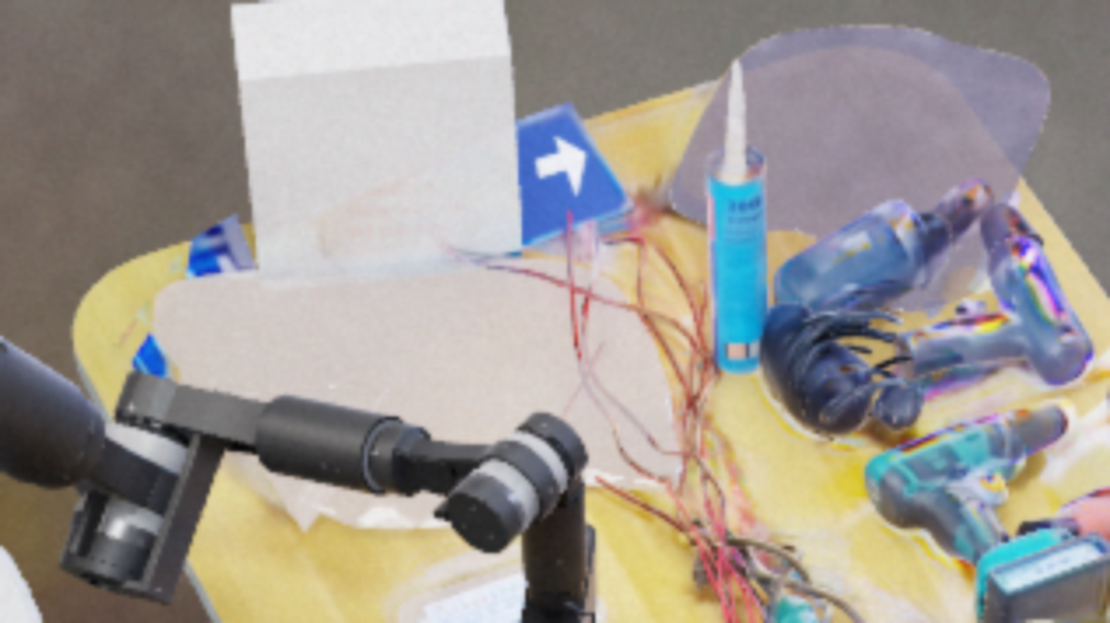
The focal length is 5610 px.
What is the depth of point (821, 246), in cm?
459.4
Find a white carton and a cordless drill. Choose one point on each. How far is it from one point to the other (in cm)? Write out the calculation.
White carton: pixel (358, 145), depth ≈ 454.2 cm
Cordless drill: pixel (1010, 271), depth ≈ 459.2 cm
Difference across the image ≈ 53.7 cm
Depth difference = 459.2 − 454.2 = 5.0 cm
Distance = √(difference across the image² + depth difference²) = √(53.7² + 5.0²) = 53.9 cm
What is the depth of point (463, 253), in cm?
464.7
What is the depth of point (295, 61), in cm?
448.7
